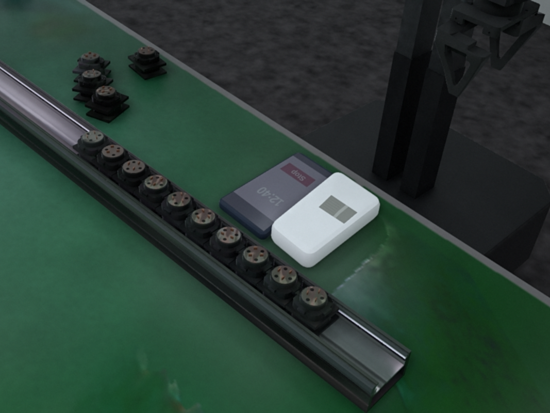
* **distance camera to the spot at pixel (462, 132):** 244.5 centimetres
* **the white power bank @ (330, 201) distance to camera:** 88.2 centimetres
* **the long rail @ (360, 350) distance from viewpoint:** 70.8 centimetres
